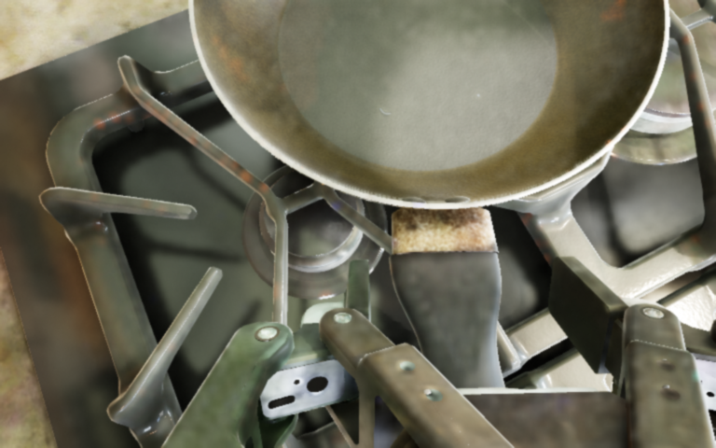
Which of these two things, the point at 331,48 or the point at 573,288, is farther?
the point at 331,48

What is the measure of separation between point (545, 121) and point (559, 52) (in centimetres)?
4.2

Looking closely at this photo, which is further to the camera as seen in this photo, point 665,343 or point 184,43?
point 184,43

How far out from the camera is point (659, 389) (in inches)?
3.37

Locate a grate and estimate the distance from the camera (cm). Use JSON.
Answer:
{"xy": [71, 194], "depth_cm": 21.5}

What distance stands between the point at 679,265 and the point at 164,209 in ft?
0.829

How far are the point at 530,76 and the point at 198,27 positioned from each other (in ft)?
0.510

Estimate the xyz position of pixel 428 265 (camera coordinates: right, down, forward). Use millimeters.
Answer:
(25, 15, 169)

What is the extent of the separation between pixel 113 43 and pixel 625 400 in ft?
1.095

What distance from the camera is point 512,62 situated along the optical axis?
0.234 m

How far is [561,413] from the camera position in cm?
9.0

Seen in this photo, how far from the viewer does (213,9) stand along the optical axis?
20.9 centimetres

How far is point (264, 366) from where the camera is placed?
0.103 metres

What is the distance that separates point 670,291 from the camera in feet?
0.852

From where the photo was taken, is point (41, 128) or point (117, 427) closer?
point (117, 427)

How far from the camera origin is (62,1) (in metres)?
0.320

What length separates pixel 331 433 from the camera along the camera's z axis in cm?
21.4

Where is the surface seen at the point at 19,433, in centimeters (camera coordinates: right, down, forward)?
(-17.4, 10.7, 24.1)
